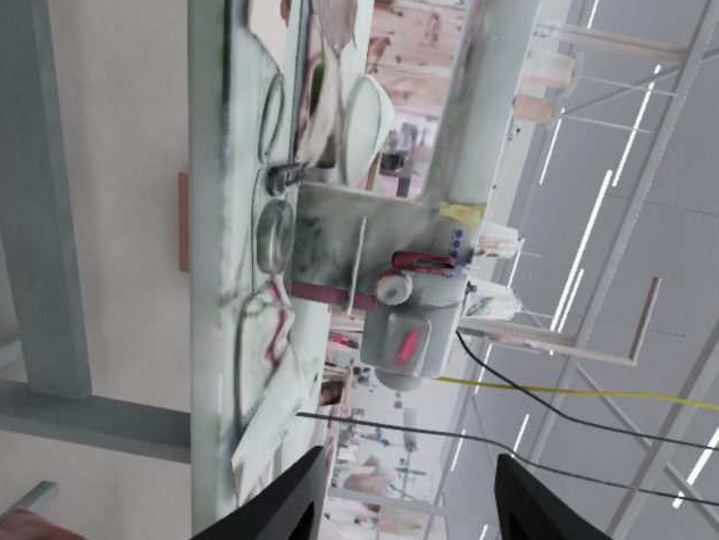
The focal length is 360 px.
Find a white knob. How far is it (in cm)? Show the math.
Position in the image: (396, 287)
Edge pixels: (373, 278), (410, 293)
Size in pixels = √((410 - 373)² + (293 - 278)²) = 40 px
Actual size ≈ 4.6 cm
Depth = focal length × actual size / size in pixels = 360 × 4.6 / 40 = 41.4 cm
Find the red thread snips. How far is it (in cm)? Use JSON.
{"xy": [401, 256], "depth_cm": 39.9}
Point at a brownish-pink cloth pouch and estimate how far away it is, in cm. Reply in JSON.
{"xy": [319, 84], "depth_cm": 35.1}
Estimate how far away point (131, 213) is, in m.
1.222
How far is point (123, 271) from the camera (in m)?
1.235
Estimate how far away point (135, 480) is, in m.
1.534
